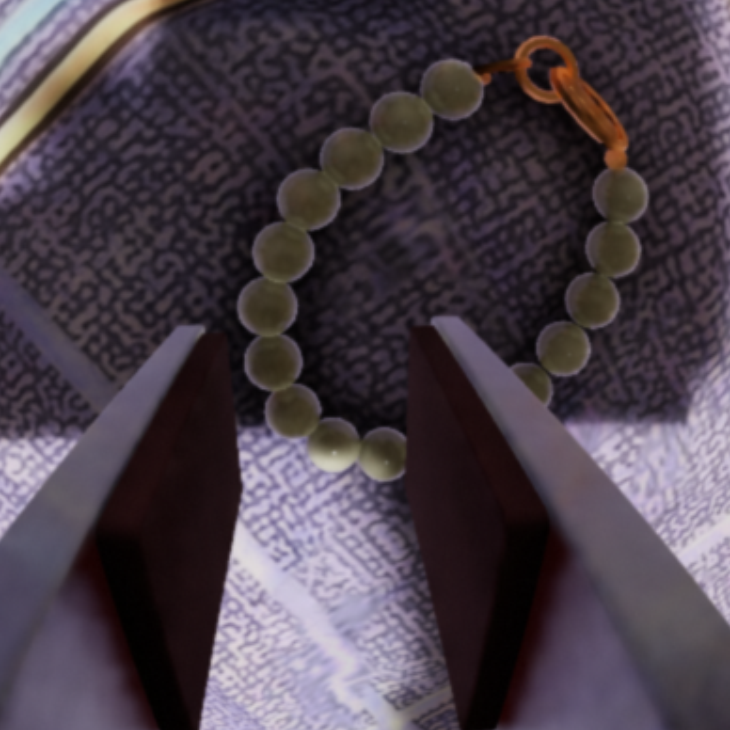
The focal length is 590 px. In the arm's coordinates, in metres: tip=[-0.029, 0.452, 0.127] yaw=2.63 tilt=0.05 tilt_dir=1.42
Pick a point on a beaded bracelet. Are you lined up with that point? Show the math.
Beaded bracelet: pixel (627, 202)
Where the gripper would land: (316, 336)
Offset right in the picture ≈ 0.050 m
Offset up in the picture ≈ 0.026 m
Picture right, in the arm's axes = (cos(yaw), sin(yaw)) = (cos(2.63), sin(2.63)) = (-0.872, 0.490)
Picture up, in the arm's axes = (-sin(yaw), cos(yaw)) = (-0.490, -0.872)
Move = offset right × picture right + offset up × picture up = 0.050 × (-0.872, 0.490) + 0.026 × (-0.490, -0.872) = (-0.056, 0.002) m
Target = tip + move = (-0.029, 0.452) + (-0.056, 0.002) = (-0.085, 0.454) m
Length of the move = √((-0.056)² + 0.002²) = 0.056 m
Lined up (within 0.02 m)? 0.056 ≥ 0.02, so no
